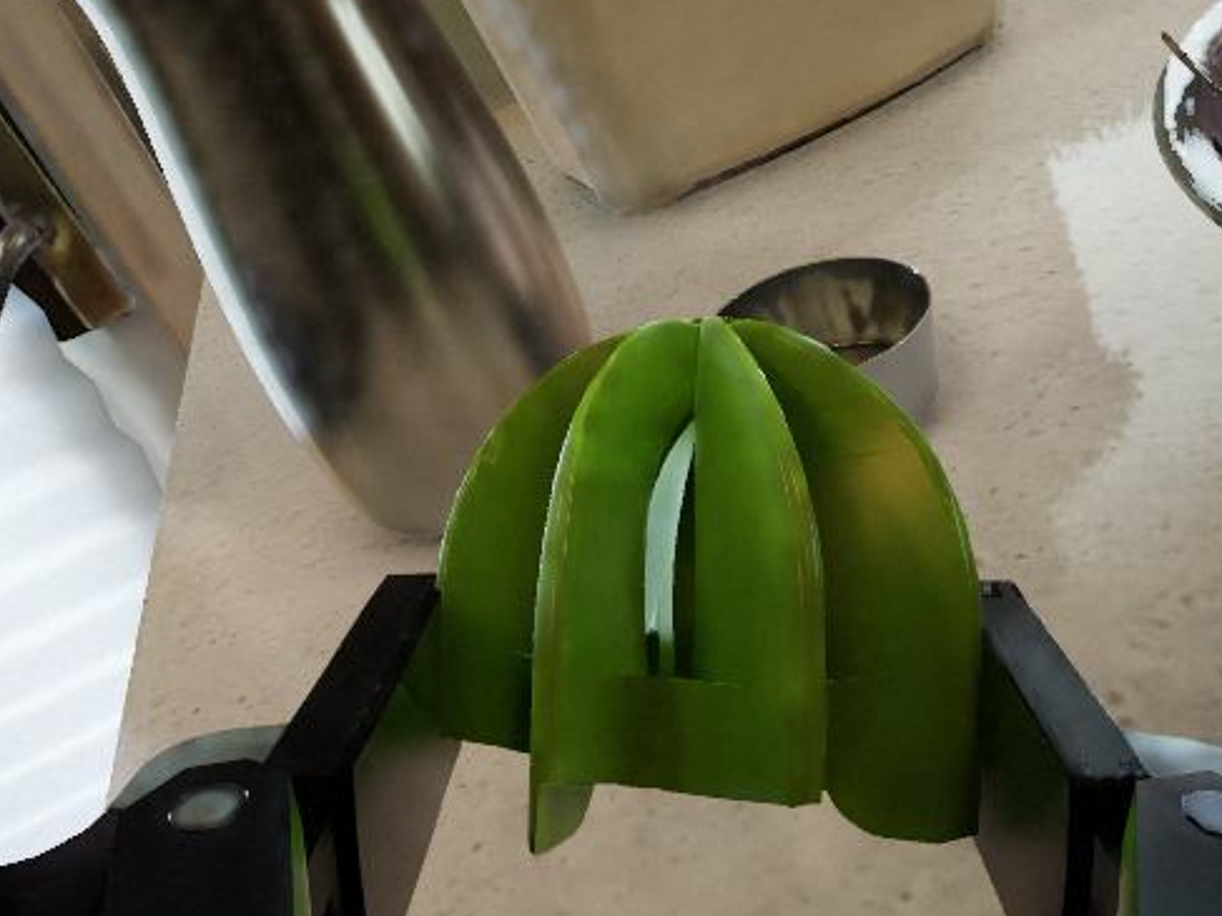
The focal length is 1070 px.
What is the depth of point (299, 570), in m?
0.290
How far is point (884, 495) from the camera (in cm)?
10.7
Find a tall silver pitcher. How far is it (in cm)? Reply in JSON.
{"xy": [375, 161], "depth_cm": 23.0}
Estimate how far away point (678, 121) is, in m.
0.397
